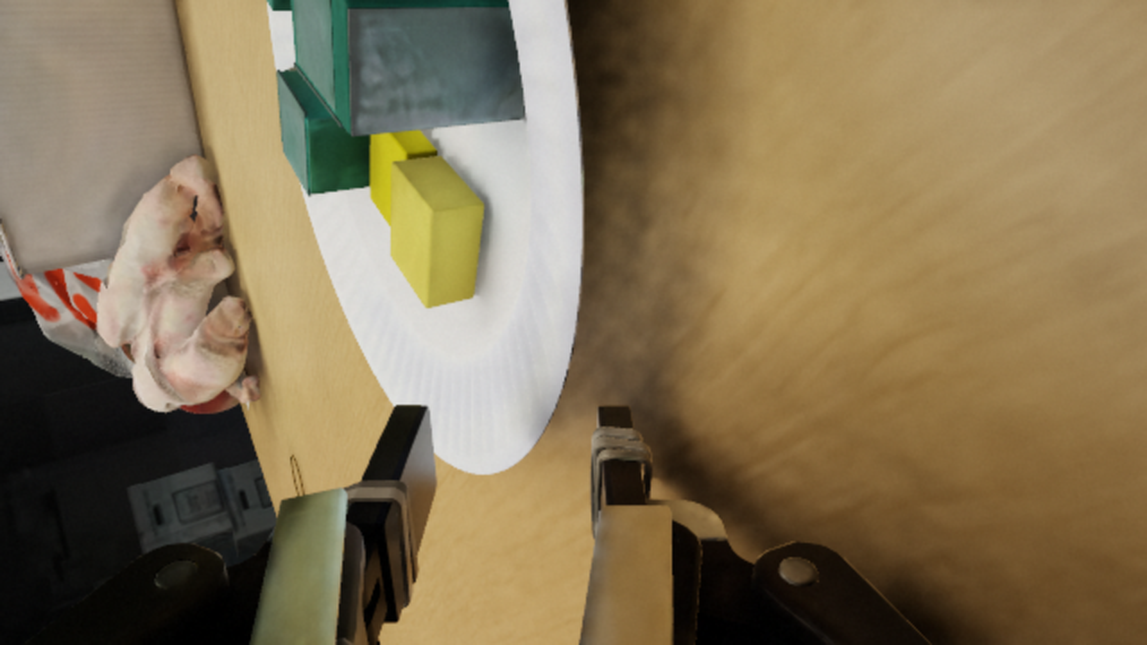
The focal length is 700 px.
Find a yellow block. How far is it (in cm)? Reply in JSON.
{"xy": [443, 248], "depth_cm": 18.6}
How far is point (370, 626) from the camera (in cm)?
10.8
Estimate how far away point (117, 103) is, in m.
0.576
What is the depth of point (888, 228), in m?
0.094
